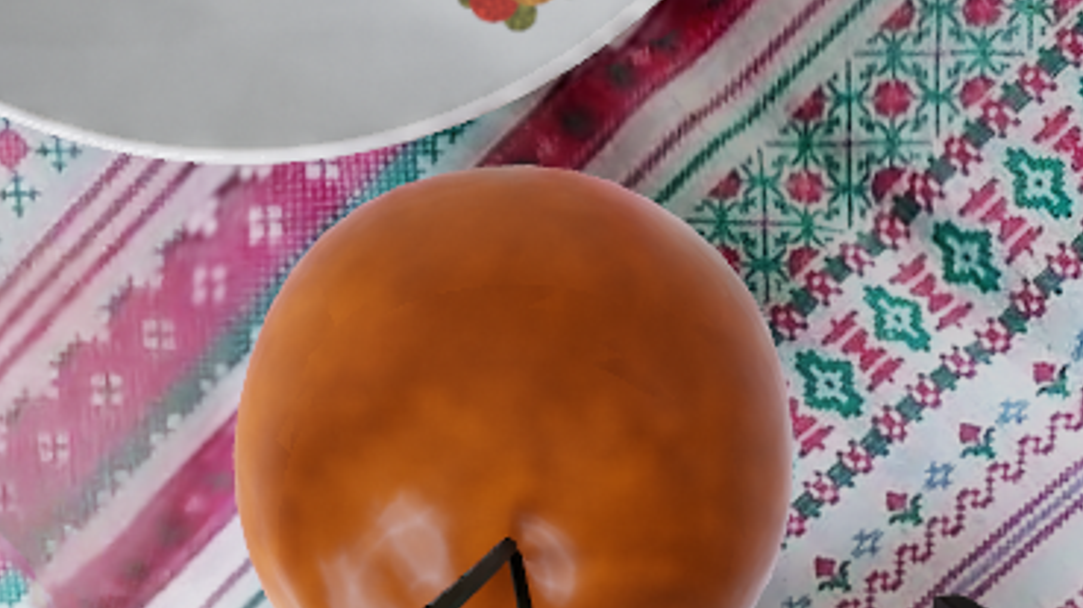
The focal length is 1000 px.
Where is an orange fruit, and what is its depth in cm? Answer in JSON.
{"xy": [556, 400], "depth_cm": 10.7}
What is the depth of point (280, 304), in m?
0.130
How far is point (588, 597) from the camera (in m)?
0.107
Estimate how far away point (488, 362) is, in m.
0.109
